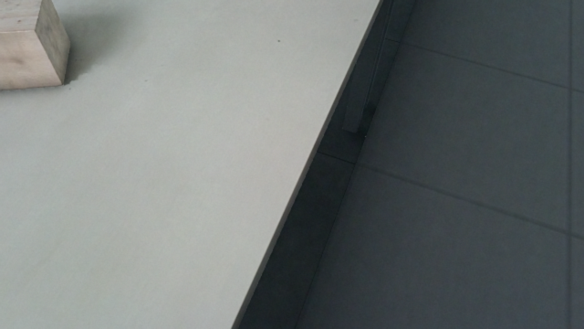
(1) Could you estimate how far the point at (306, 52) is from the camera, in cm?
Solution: roughly 44.1 cm
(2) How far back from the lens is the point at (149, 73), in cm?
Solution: roughly 41.3 cm
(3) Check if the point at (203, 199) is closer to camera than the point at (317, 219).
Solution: yes
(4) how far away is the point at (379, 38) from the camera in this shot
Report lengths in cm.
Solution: roughly 107.4 cm
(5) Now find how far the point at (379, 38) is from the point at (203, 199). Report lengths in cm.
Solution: roughly 85.6 cm
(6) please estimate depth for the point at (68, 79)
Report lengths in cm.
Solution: roughly 40.4 cm
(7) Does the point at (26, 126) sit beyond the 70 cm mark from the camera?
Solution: no
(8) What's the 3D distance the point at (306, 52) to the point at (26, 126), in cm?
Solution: roughly 26.0 cm
